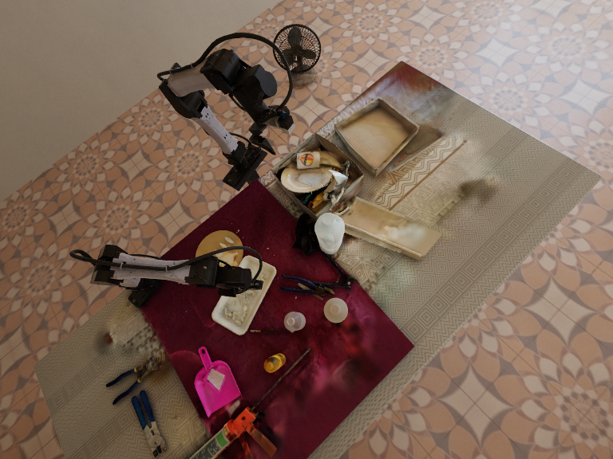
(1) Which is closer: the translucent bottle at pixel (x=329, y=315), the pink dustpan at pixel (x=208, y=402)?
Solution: translucent bottle
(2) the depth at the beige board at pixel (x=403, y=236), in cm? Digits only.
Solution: 90
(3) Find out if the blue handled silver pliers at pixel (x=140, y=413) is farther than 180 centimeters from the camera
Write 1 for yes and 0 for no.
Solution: 0
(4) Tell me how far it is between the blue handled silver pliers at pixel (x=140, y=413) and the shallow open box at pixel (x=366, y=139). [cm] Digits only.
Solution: 137
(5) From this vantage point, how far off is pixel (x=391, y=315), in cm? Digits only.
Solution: 88
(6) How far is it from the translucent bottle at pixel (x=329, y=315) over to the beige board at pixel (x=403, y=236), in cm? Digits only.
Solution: 39
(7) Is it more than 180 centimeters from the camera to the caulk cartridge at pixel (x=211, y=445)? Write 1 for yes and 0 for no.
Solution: 0
